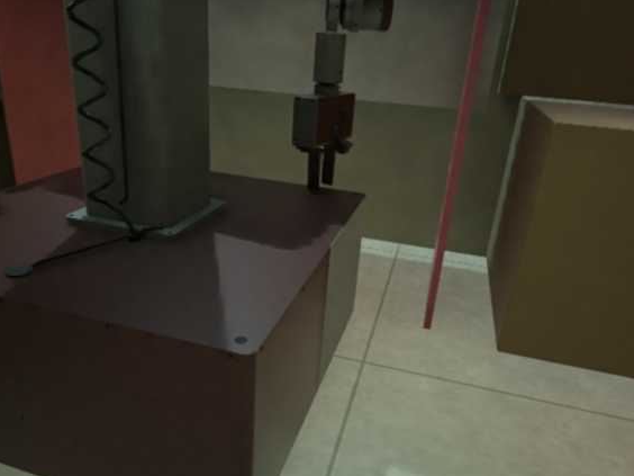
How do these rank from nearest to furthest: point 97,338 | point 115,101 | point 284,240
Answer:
point 97,338 < point 115,101 < point 284,240

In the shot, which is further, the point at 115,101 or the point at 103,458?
the point at 115,101

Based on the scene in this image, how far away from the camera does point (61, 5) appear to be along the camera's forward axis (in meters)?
1.224

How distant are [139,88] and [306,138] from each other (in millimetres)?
304

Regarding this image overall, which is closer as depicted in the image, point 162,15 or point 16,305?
point 16,305

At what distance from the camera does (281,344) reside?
0.550 metres

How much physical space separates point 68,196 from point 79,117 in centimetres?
21.1

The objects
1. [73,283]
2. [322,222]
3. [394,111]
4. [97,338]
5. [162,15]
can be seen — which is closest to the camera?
[97,338]

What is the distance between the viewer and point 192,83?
70.4cm

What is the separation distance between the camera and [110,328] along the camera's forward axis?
1.628 ft

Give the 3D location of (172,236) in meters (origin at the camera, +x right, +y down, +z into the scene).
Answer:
(-0.197, -0.002, 0.687)

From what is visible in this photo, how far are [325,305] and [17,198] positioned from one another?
0.530m

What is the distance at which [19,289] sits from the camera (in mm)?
541

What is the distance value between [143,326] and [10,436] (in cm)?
27.9

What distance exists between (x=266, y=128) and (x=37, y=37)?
0.667m

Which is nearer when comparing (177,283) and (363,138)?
(177,283)

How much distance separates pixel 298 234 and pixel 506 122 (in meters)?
0.925

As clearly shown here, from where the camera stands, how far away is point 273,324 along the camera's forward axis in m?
0.514

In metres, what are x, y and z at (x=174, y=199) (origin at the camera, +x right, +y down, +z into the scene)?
(-0.200, -0.054, 0.706)

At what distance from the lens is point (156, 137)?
2.160ft

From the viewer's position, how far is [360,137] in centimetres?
154.2

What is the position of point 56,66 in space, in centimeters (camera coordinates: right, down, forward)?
(-64.3, -42.2, 124.3)

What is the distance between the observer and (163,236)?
686 mm
